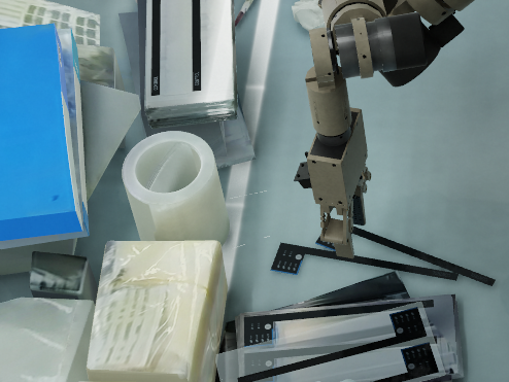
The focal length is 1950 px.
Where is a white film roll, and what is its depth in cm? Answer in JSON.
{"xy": [187, 165], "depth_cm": 235.5}
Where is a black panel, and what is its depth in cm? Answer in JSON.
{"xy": [287, 255], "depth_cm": 235.0}
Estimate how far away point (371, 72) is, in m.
2.040
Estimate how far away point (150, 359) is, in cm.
215.2
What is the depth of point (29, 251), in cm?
232.7
